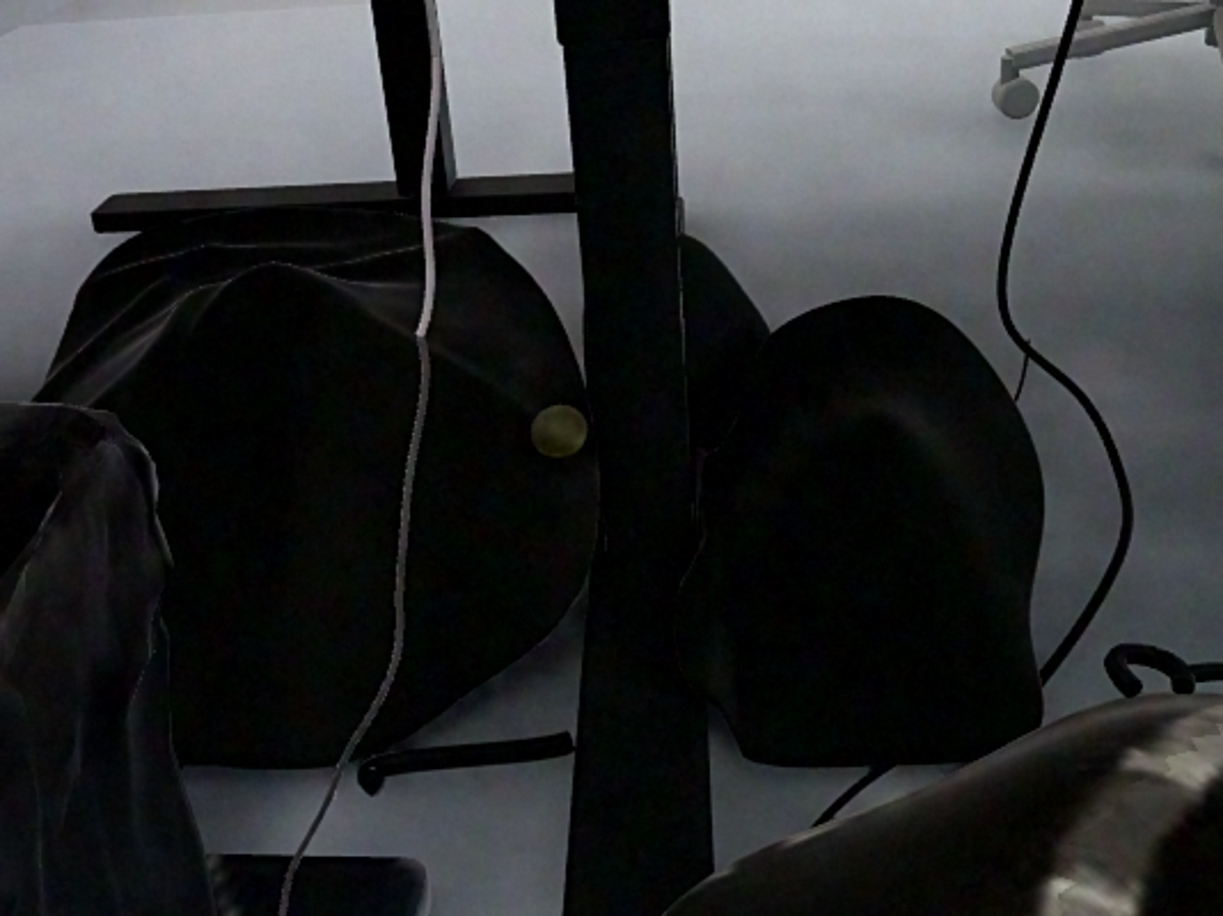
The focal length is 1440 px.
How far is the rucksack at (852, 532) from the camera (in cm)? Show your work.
Physical span ~ 24.4 cm
Edge pixels: (703, 532), (1043, 532)
Apparent span = 1043 - 703 = 340 px
Depth = focal length * physical span / apparent span = 1440 * 24.4 / 340 = 103.3 cm
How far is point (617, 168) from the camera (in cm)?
96.5
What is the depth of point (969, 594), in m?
0.944
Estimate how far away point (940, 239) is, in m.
1.722
